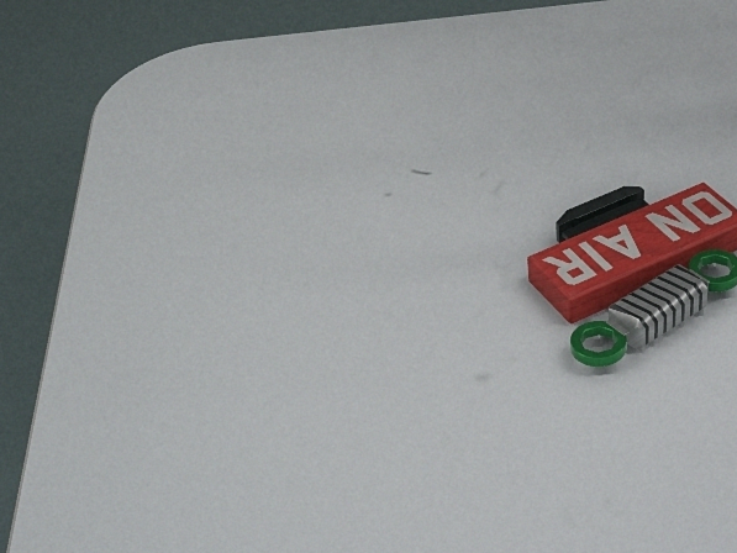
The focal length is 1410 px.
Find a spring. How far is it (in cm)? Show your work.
Position in the image: (633, 314)
Edge pixels: (642, 285), (670, 329)
Size in pixels = sqrt((670 - 642)^2 + (329 - 285)^2) = 52 px
Actual size ≈ 1.7 cm
Depth = focal length * actual size / size in pixels = 1410 * 1.7 / 52 = 46.1 cm
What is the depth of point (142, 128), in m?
0.576
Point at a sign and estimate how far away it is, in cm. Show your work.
Position in the image: (646, 245)
Edge pixels: (532, 283), (723, 198)
Size in pixels = sqrt((723 - 532)^2 + (283 - 198)^2) = 209 px
Actual size ≈ 7.5 cm
Depth = focal length * actual size / size in pixels = 1410 * 7.5 / 209 = 50.6 cm
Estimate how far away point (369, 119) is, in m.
0.568
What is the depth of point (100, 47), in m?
2.107
